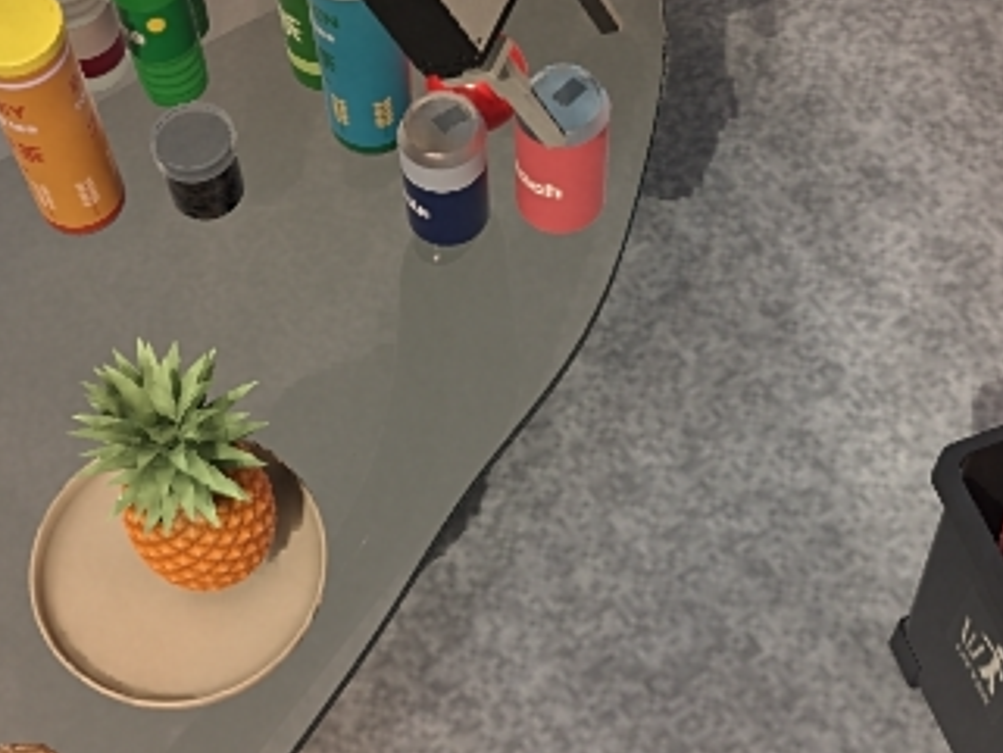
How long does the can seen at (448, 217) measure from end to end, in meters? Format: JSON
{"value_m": 0.11}
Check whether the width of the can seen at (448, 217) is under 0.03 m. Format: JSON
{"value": false}
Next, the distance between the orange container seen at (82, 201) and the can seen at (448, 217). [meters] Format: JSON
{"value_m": 0.27}
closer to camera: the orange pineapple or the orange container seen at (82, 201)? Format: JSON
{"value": "orange pineapple"}
